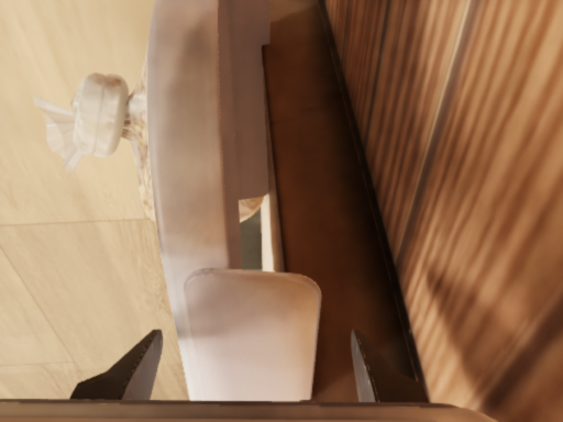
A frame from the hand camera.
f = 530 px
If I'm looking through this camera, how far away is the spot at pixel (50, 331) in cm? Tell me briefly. 109.7 cm.
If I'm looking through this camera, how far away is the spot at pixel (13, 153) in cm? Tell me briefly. 73.5 cm.
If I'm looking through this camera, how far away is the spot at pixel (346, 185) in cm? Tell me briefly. 24.2 cm.
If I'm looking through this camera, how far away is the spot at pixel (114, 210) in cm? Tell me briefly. 83.5 cm.
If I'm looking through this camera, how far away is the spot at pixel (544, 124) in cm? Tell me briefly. 9.7 cm.
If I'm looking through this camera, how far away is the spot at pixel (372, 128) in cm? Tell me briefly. 23.1 cm.
